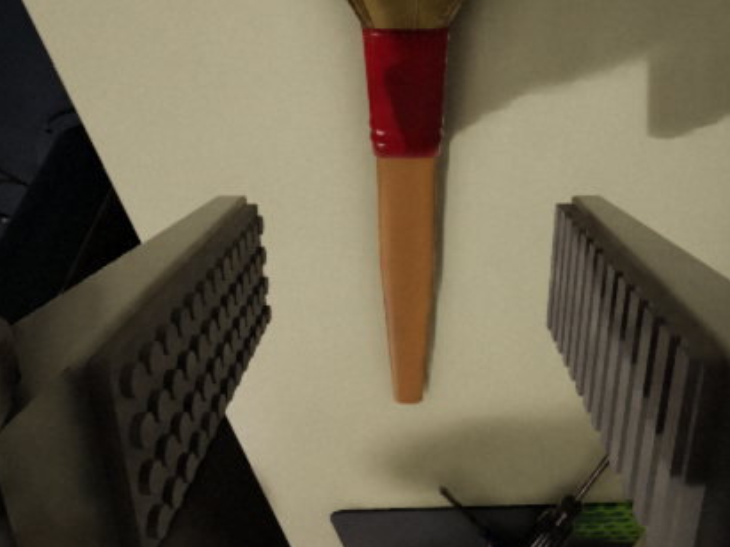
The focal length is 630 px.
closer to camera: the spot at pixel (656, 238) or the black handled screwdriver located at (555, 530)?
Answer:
The spot at pixel (656, 238).
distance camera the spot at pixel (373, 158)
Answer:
17.1 centimeters.
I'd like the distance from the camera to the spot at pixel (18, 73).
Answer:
73.4 centimeters.
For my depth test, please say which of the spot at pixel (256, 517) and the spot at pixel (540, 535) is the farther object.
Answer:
The spot at pixel (256, 517).
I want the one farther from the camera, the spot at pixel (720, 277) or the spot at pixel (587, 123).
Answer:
The spot at pixel (587, 123).
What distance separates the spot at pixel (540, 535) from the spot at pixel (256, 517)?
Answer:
26.6 centimeters.
